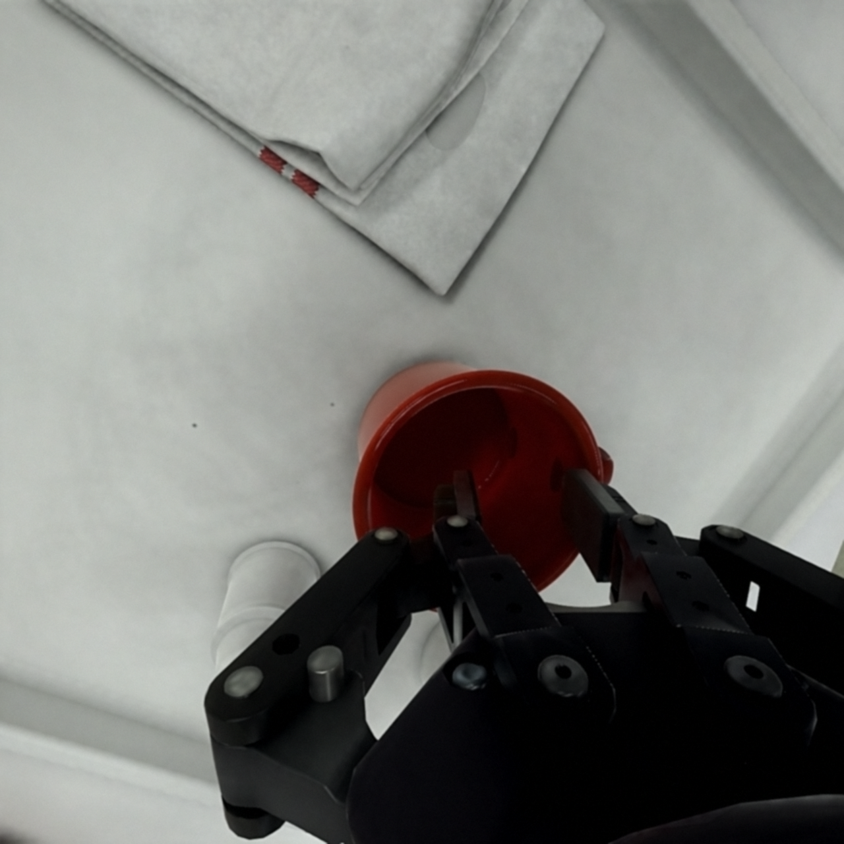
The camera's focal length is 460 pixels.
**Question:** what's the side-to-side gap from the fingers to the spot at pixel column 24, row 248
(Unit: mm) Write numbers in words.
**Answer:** One hundred ninety-two millimetres to the left.

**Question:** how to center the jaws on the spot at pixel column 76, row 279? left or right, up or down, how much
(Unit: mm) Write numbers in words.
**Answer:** One hundred seventy-six millimetres to the left and seventy-five millimetres up.

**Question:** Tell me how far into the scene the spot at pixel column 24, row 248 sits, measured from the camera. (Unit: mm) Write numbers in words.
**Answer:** One hundred eighty-four millimetres.

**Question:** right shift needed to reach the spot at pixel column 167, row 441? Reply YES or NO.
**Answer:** NO.

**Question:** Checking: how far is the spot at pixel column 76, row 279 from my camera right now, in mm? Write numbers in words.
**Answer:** One hundred ninety millimetres.

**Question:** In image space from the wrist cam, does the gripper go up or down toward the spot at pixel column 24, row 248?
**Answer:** Up.

